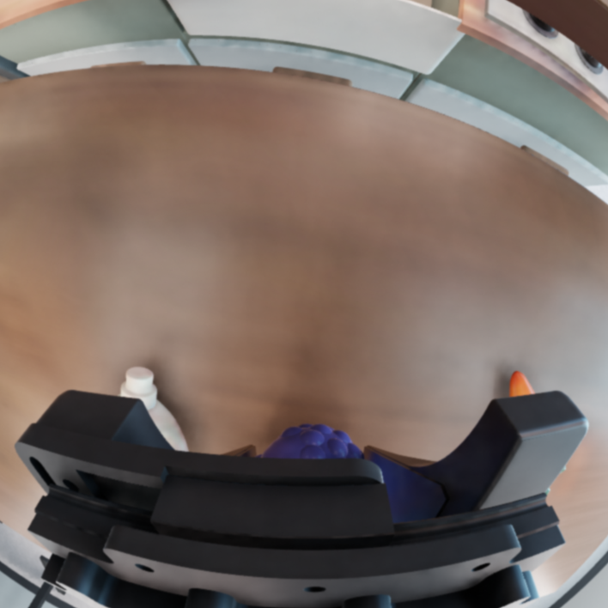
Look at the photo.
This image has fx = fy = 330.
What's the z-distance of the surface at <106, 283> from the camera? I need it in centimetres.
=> 14.5 cm
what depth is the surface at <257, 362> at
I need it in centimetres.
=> 15.4 cm
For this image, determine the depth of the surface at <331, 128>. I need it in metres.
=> 0.131 m
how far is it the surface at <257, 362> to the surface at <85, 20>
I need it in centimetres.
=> 42.6 cm
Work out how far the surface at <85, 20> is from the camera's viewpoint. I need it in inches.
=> 8.3 in
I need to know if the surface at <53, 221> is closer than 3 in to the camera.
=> No
